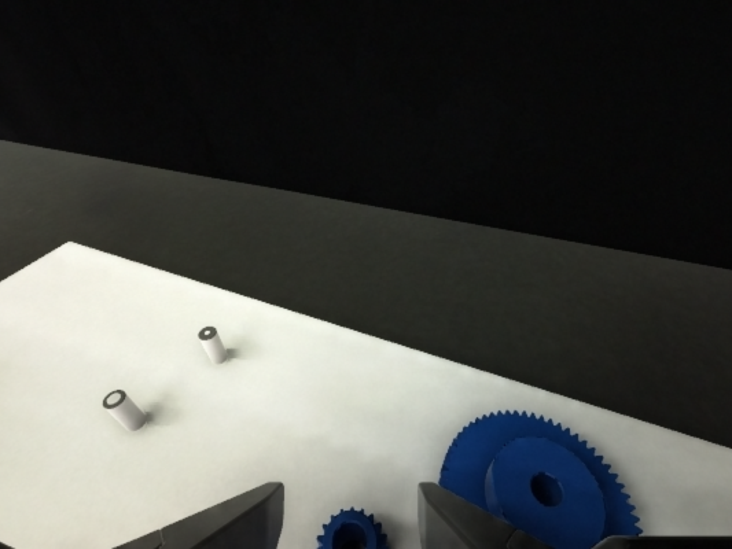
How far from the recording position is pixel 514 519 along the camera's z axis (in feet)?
0.341

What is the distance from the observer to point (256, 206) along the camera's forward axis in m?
0.285

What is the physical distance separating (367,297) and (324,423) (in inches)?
3.14

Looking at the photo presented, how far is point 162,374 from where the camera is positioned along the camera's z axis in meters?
0.167

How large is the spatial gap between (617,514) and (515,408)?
0.150 feet

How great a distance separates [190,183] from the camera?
1.033 ft

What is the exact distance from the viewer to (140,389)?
0.530 feet

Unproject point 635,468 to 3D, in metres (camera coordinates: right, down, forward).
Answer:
(0.100, 0.072, 0.132)

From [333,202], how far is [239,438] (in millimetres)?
190

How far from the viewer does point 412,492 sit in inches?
5.05

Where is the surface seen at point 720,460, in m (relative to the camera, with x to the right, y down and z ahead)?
(0.134, 0.070, 0.133)

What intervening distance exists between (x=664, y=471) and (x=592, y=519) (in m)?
0.052

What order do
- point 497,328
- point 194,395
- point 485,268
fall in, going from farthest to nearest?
point 485,268 → point 497,328 → point 194,395

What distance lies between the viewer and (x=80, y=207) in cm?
28.8

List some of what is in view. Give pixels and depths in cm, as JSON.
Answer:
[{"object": "blue gear", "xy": [359, 526], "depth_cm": 10.6}]

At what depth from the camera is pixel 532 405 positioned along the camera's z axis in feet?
0.495

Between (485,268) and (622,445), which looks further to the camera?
(485,268)

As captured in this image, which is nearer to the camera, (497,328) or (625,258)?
(497,328)
